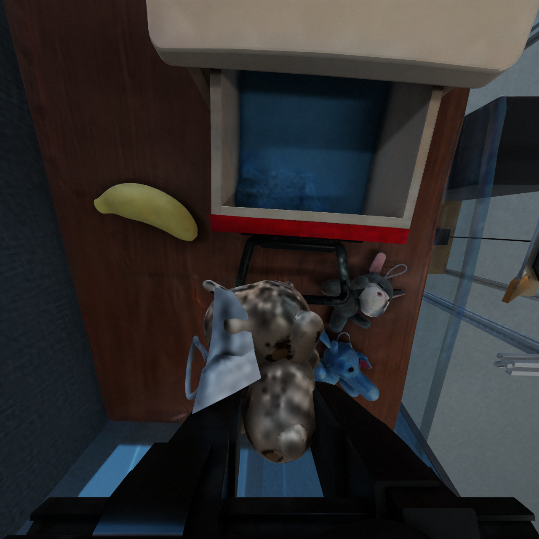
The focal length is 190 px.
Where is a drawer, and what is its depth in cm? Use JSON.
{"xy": [403, 169], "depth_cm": 10.7}
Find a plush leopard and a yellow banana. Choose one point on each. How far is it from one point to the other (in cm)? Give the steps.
Plush leopard: at (260, 333), depth ≈ 6.5 cm
Yellow banana: at (150, 208), depth ≈ 15.9 cm
Offset in the image plane ≈ 12.4 cm
Depth offset = 15.9 − 6.5 = 9.4 cm
Total distance = √(offset in the image plane² + depth offset²) = √(12.4² + 9.4²) = 15.6 cm
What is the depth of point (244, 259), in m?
0.15
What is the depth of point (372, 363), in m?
0.23
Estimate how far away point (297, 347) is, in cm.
6.6
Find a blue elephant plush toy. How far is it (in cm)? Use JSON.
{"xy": [353, 381], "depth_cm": 18.6}
